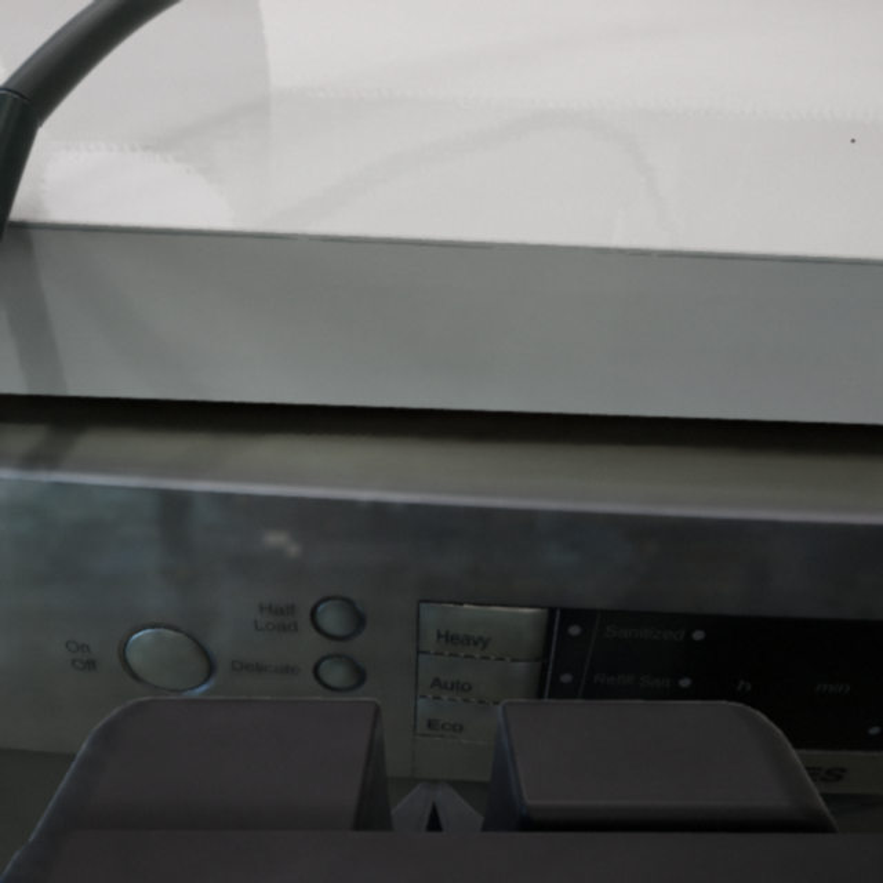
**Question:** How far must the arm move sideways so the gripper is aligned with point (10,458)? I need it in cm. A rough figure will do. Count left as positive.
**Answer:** +9

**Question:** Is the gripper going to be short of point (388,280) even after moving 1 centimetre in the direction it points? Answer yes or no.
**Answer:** yes

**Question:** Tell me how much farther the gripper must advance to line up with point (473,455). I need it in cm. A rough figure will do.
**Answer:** 4

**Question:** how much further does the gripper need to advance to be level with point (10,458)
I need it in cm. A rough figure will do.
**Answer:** 3

